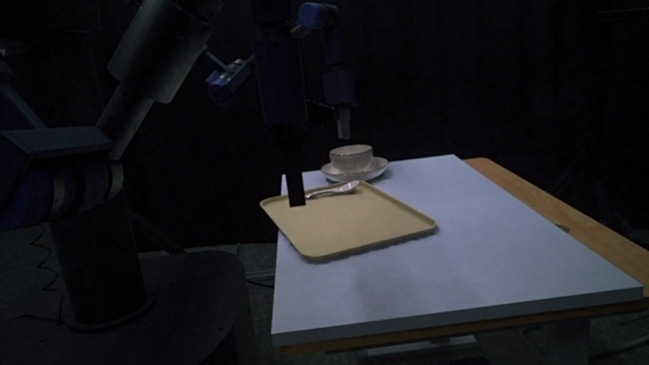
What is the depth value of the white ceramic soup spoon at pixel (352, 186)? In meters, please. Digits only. 1.2
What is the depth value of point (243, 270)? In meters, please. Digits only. 1.3
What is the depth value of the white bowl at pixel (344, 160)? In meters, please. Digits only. 1.2
